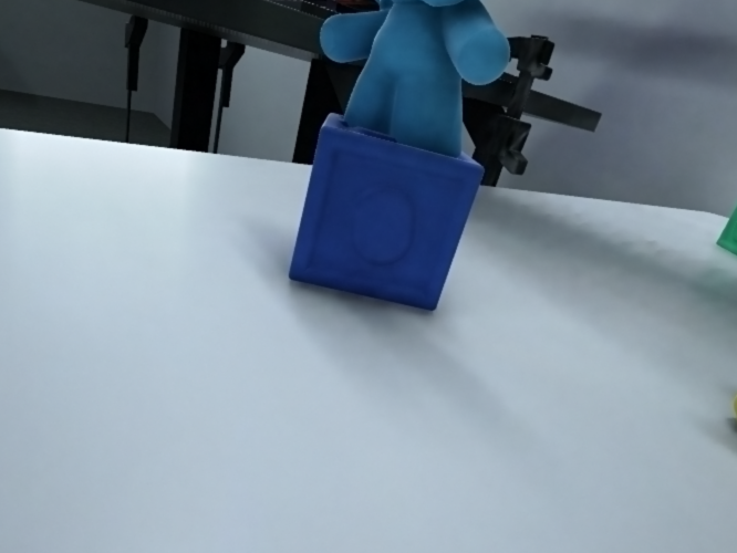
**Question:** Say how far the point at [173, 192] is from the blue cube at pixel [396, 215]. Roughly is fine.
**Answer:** The distance from the point at [173, 192] to the blue cube at pixel [396, 215] is 12 cm.

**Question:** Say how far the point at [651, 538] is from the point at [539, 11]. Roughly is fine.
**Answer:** The distance from the point at [651, 538] to the point at [539, 11] is 127 cm.

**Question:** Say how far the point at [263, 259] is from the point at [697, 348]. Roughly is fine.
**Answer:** The distance from the point at [263, 259] to the point at [697, 348] is 19 cm.

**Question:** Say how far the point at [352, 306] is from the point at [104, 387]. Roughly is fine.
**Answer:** The distance from the point at [352, 306] to the point at [104, 387] is 8 cm.

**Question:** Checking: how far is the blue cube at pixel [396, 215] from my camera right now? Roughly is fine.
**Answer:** Along the camera's viewing axis, the blue cube at pixel [396, 215] is 15 cm out.

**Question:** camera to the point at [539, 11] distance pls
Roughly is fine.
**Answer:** From where the picture was taken, the point at [539, 11] is about 110 cm away.

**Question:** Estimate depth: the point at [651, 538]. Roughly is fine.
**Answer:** The distance between the lens and the point at [651, 538] is 10 cm.

